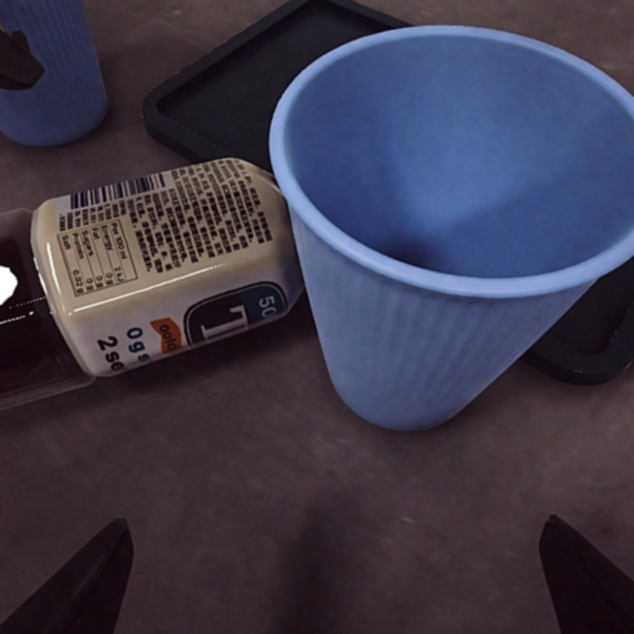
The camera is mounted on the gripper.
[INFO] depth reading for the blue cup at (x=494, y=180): 6.3 inches.
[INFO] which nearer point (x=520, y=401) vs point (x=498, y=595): Point (x=498, y=595).
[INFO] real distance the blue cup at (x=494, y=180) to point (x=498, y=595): 5.0 inches.
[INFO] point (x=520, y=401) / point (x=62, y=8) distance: 9.9 inches.
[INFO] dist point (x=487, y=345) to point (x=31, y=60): 4.2 inches.
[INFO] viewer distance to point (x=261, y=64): 11.9 inches.
